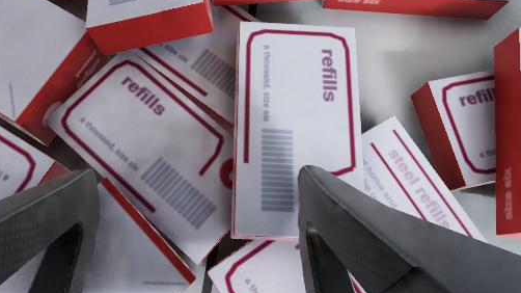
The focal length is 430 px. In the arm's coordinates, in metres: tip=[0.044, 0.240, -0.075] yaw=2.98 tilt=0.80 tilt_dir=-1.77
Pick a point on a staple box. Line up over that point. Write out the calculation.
Staple box: at (450, 108)
Spot straight below the gripper: (198, 198)
Gap right in the image ≈ 0.082 m
Gap up in the image ≈ 0.031 m
Image right, in the arm's axes = (cos(yaw), sin(yaw)) = (cos(2.98), sin(2.98)) = (-0.987, 0.161)
Image up, in the arm's axes = (-sin(yaw), cos(yaw)) = (-0.161, -0.987)
Move = gap right * image right + gap up * image up = 0.082 * (-0.987, 0.161) + 0.031 * (-0.161, -0.987) = (-0.086, -0.017) m
New position = tip + move = (0.044, 0.240) + (-0.086, -0.017) = (-0.042, 0.223) m
Distance to move = sqrt((-0.086)^2 + (-0.017)^2) = 0.088 m
Lined up before the move (within 0.02 m)? 0.088 >= 0.02, so no
